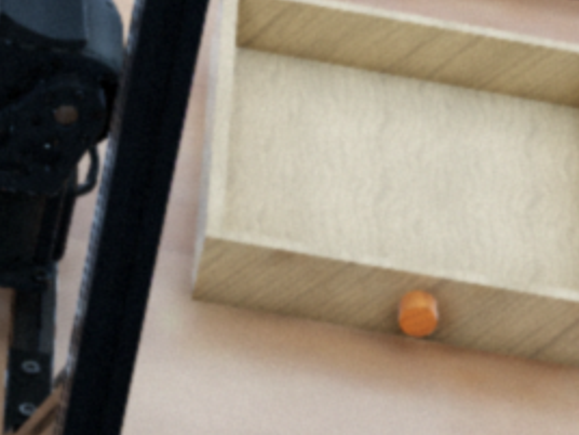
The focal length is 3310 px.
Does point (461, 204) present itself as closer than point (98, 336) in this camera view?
No

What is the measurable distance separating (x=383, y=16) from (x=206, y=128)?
0.129 meters

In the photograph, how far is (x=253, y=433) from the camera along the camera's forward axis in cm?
153.2

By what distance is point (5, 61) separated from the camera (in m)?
1.448

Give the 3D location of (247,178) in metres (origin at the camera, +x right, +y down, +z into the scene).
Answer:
(-0.021, -0.020, 1.689)

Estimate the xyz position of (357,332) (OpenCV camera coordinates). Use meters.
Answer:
(0.033, 0.056, 1.611)

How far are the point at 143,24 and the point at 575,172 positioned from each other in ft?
2.482

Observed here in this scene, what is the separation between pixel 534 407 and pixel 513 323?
4.4cm

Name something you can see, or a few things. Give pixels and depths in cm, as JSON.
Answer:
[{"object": "box", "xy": [452, 185], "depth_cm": 172.2}]

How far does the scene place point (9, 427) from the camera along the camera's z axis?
1.466 m

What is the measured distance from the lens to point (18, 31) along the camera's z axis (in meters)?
1.441

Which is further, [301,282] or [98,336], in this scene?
[301,282]

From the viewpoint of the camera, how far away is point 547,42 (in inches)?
70.34

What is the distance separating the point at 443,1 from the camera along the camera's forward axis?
1.877 meters

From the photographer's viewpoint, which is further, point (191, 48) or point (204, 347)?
point (204, 347)

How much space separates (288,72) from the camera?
177.7 centimetres

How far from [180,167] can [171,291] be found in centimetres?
10.5

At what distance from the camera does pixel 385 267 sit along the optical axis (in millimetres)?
1591
